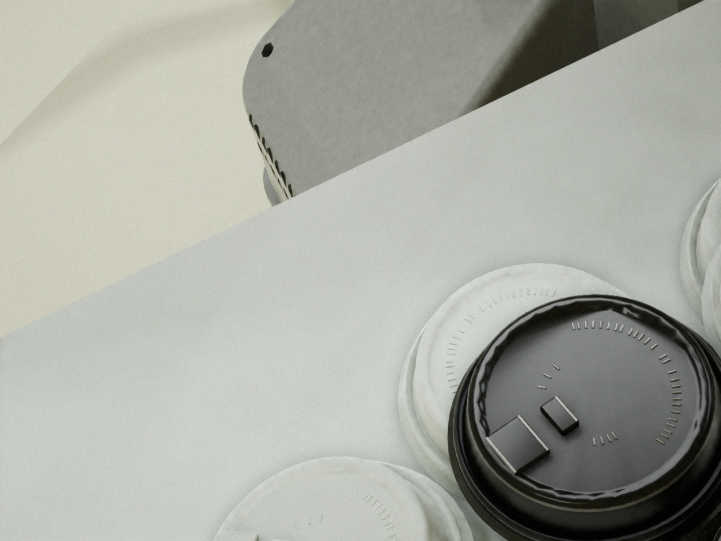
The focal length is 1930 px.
Prompt: Straight-line distance, the surface at <502, 393> to the surface at <423, 36>? Measure in inches. Answer in a sentence.
Response: I'd say 30.1in.

Prompt: Of the surface at <451, 94> and the surface at <420, 410>, which sits deeper in the scene? Answer in a sentence.
Response: The surface at <451, 94> is further.

Prompt: What distance separates the surface at <566, 481> from the camera? Measure in inches. Tell me briefly.
Response: Approximately 20.7in.

Prompt: The surface at <502, 393> vs the surface at <423, 36>, which is nearer the lens? Answer in a sentence.
Response: The surface at <502, 393> is in front.

Prompt: Which would the camera see as farther away: the surface at <334, 7> or the surface at <477, 397>? Answer in a sentence.
Response: The surface at <334, 7> is more distant.

Prompt: How much is the distance from the surface at <334, 7> to the surface at <420, 410>? Measure in inches. Tell me briefly.
Response: About 31.6in, straight-line.

